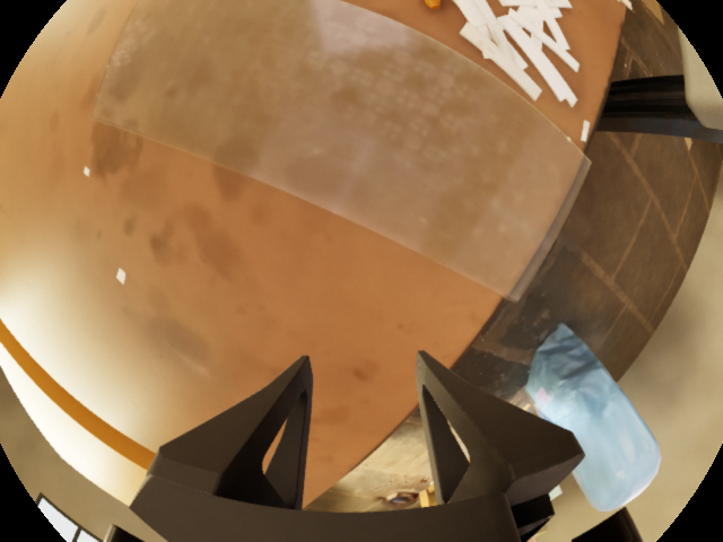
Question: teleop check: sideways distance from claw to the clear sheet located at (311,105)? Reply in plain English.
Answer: The lateral offset of the clear sheet located at (311,105) from the gripper fingertips is 37 mm to the left.

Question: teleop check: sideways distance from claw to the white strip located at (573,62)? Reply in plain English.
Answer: The lateral offset of the white strip located at (573,62) from the gripper fingertips is 204 mm to the right.

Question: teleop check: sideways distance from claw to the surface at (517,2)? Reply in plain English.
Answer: The lateral offset of the surface at (517,2) from the gripper fingertips is 140 mm to the right.

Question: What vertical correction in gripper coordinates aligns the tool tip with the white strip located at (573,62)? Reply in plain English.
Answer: The up/down move of the end effector in its own frame that lines it up with the white strip located at (573,62) is 205 mm up.

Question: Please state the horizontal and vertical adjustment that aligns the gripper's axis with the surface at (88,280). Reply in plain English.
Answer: The alignment correction needed for the surface at (88,280) in the tool frame is 360 mm to the left and 23 mm down.

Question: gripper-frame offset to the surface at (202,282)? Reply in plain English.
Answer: The TCP reaches the surface at (202,282) after a tool-frame translation of 155 mm to the left, 23 mm down and 131 mm forward.

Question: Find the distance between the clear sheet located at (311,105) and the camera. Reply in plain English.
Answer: Looking through the camera, the clear sheet located at (311,105) is about 180 mm away.

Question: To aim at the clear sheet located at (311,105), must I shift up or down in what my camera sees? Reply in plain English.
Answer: To be aimed dead at the clear sheet located at (311,105), I should move in my camera view up.

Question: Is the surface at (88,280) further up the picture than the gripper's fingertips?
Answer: Yes.

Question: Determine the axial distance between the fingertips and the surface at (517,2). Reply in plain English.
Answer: Projected onto the approach axis, the distance from the fingertips to the surface at (517,2) comes to 124 mm.

